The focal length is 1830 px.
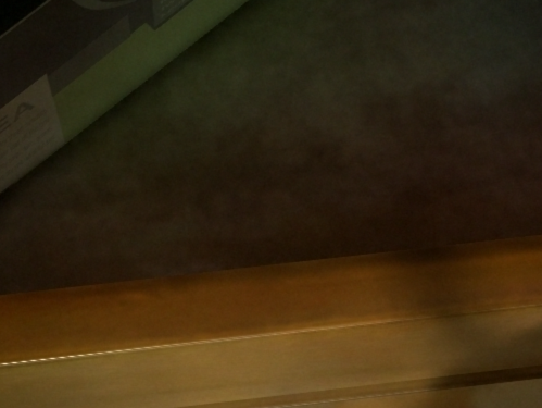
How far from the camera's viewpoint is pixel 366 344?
0.881 feet

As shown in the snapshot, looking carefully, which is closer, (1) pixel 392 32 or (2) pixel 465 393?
(2) pixel 465 393

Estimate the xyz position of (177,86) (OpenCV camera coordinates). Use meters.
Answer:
(-0.021, -0.026, 0.410)

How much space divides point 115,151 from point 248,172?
0.098ft

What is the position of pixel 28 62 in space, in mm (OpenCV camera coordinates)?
(-46, -27, 348)

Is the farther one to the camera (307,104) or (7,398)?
(307,104)

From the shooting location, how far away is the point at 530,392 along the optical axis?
300 millimetres

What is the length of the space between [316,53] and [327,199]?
34 mm

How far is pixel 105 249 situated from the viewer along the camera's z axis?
1.313 ft

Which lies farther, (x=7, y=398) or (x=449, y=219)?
(x=449, y=219)

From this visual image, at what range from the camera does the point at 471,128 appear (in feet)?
1.34

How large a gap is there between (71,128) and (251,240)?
46 mm

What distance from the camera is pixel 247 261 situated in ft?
1.31

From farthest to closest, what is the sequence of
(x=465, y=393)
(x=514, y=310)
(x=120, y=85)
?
(x=120, y=85) > (x=465, y=393) > (x=514, y=310)

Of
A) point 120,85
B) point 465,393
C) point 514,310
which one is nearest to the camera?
point 514,310

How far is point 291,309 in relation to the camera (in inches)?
10.32

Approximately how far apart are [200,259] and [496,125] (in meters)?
0.07

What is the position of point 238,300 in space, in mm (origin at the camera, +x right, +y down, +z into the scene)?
(-5, 14, 262)

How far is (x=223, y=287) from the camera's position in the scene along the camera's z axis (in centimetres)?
26.3

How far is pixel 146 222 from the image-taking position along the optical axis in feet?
1.32

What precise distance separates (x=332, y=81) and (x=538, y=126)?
0.155ft

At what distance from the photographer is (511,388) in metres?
0.29
